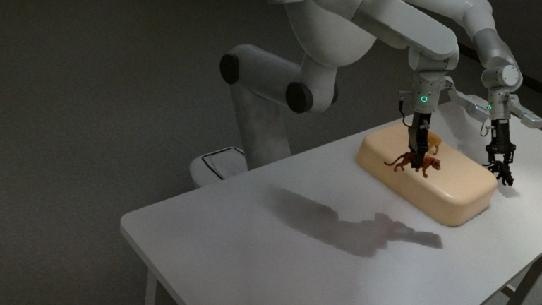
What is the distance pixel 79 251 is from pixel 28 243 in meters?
0.192

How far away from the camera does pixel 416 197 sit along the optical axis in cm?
138.2

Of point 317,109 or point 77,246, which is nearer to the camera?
point 317,109

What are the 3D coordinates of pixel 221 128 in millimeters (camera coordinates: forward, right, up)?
(2983, -276, 135)

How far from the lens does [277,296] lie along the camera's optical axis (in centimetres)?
105.7

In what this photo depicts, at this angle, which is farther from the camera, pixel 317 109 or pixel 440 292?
pixel 317 109

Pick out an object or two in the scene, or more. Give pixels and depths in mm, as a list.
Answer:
- black animal toy [505,176]: 1503 mm
- orange tiger toy [428,162]: 1228 mm

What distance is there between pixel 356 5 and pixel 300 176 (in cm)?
49.5

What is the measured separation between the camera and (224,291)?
1.042 meters

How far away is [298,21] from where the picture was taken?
1.506 m

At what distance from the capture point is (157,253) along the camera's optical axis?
1.090 meters

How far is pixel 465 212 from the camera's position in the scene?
1.345 metres

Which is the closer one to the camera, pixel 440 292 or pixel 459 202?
pixel 440 292

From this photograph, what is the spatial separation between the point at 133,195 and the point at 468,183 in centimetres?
150.0

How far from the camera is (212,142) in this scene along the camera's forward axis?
9.337ft

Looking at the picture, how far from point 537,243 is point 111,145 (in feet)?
6.453

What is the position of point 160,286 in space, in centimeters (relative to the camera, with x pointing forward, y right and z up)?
(124.2, -25.5, -31.0)

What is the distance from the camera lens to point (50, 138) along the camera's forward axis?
8.572 ft
